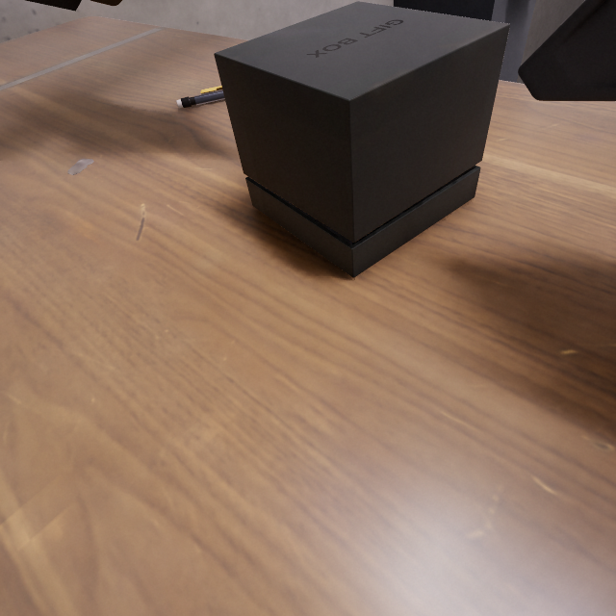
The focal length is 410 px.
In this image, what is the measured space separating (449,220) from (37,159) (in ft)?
1.021

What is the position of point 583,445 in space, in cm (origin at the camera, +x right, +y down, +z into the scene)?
(8.6, 4.3, 12.8)

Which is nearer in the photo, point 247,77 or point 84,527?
point 84,527

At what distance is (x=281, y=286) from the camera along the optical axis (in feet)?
0.630

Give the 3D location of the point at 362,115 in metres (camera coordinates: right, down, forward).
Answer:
(0.018, -0.065, 0.139)

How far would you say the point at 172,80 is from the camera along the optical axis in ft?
1.334

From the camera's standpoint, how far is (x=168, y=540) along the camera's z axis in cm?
12.4

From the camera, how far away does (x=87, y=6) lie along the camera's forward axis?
666mm

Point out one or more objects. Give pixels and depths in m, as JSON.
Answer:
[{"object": "writing utensil", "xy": [206, 93], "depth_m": 0.349}, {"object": "black box", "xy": [387, 73], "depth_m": 0.143}]

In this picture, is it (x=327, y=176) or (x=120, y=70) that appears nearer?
(x=327, y=176)

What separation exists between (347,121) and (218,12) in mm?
888

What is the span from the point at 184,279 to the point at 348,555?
142mm

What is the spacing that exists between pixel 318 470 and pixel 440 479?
0.038 meters

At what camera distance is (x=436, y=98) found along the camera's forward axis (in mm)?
158

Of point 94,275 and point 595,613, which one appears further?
point 94,275

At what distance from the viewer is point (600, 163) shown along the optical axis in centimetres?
22.8

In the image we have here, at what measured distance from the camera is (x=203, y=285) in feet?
0.653

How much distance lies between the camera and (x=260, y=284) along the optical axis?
0.195 metres
